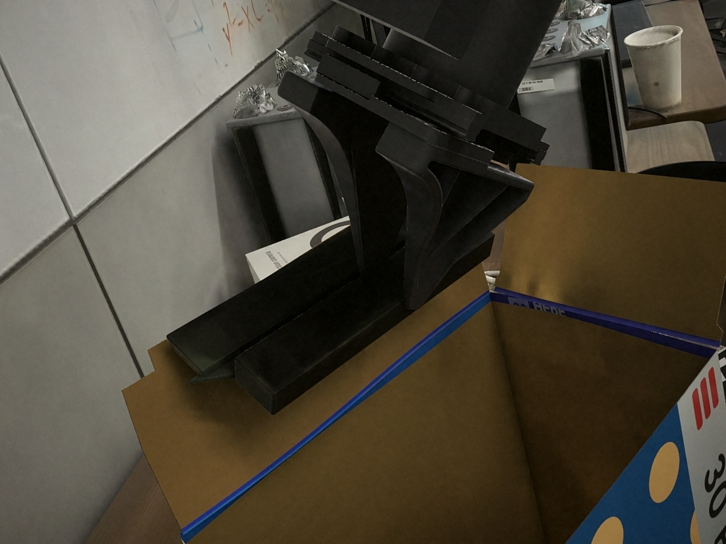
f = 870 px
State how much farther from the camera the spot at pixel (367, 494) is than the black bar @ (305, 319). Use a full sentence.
From the camera, the spot at pixel (367, 494) is more distant than the black bar @ (305, 319) by 0.098 meters.

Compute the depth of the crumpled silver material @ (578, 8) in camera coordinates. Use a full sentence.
From the viewpoint of this photo, the crumpled silver material @ (578, 8) is 1.160 meters away.

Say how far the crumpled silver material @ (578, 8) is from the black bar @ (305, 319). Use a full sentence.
The segment joining the crumpled silver material @ (578, 8) and the black bar @ (305, 319) has a length of 0.914 meters.

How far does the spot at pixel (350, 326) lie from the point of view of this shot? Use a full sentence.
The spot at pixel (350, 326) is at a depth of 0.388 meters.

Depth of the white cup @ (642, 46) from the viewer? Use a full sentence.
From where the picture was taken, the white cup @ (642, 46) is about 1.294 meters away.

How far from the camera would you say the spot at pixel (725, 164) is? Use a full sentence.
As far as I can tell, the spot at pixel (725, 164) is 0.975 meters from the camera.

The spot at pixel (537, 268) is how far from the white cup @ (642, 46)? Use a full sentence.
The spot at pixel (537, 268) lies at a distance from the white cup @ (642, 46) of about 0.913 meters.

